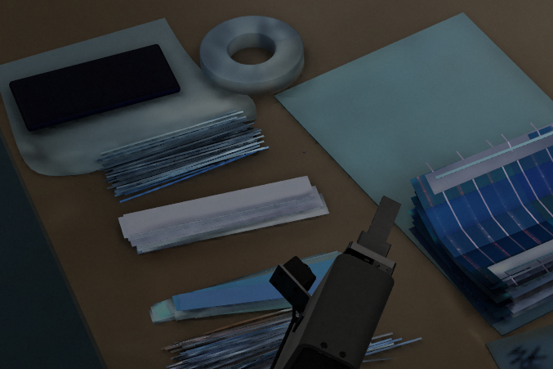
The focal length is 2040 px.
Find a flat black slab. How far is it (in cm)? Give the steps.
Pixel: (45, 97)
Edges: (18, 107), (170, 67)
Size in the image = √((170 − 18)² + (107 − 67)²) = 157 px
True size ≈ 17.4 cm
Distance = focal length × true size / size in the image = 2040 × 17.4 / 157 = 226.1 cm
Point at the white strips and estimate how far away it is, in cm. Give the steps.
Pixel: (207, 218)
Edges: (123, 235), (321, 193)
Size in the image = √((321 − 123)² + (235 − 193)²) = 202 px
True size ≈ 21.3 cm
Distance = focal length × true size / size in the image = 2040 × 21.3 / 202 = 215.1 cm
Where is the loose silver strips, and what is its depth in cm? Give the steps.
Pixel: (236, 125)
Edges: (99, 170), (254, 122)
Size in the image = √((254 − 99)² + (170 − 122)²) = 162 px
True size ≈ 17.7 cm
Distance = focal length × true size / size in the image = 2040 × 17.7 / 162 = 222.9 cm
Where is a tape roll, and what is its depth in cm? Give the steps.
Pixel: (227, 76)
Edges: (199, 56), (303, 56)
Size in the image = 303 − 199 = 104 px
True size ≈ 11.7 cm
Distance = focal length × true size / size in the image = 2040 × 11.7 / 104 = 229.5 cm
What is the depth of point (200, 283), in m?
2.07
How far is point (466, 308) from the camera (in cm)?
204.5
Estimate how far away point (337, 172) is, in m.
2.19
